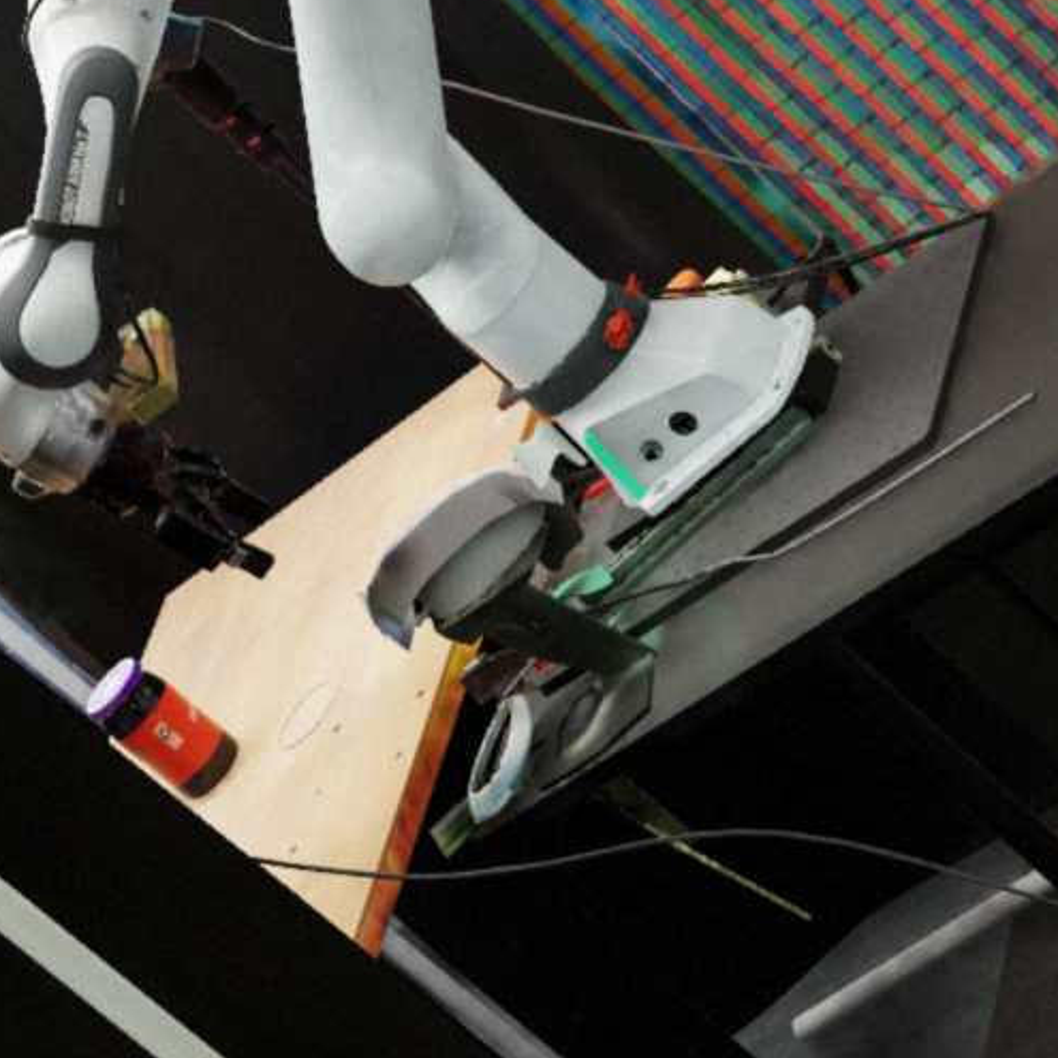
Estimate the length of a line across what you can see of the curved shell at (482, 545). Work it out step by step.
Physical span ≈ 22.2 cm
Edge pixels: (384, 637), (581, 455)
Span in pixels = √((581 − 384)² + (637 − 455)²) = 268 px
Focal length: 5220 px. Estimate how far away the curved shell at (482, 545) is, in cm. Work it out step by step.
Depth = focal length × physical span / span in pixels = 5220 × 22.2 / 268 = 432.4 cm
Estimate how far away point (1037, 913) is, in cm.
535.0
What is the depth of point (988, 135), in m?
4.978
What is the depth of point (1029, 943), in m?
5.322
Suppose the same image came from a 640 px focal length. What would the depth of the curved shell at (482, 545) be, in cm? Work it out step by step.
Depth = focal length × physical span / span in pixels = 640 × 22.2 / 268 = 53.0 cm
